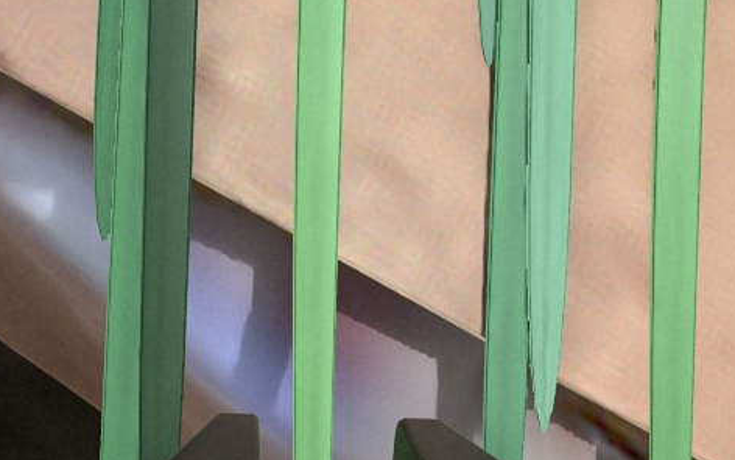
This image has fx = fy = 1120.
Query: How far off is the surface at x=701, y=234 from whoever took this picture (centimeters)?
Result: roughly 13.5 centimeters
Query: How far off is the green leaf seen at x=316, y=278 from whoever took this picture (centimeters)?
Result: roughly 12.9 centimeters
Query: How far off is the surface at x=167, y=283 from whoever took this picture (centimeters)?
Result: roughly 12.6 centimeters
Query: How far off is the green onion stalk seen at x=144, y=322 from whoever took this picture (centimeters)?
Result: roughly 12.5 centimeters
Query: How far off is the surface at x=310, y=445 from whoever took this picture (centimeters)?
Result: roughly 12.9 centimeters
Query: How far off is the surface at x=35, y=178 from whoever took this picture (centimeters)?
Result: roughly 14.6 centimeters
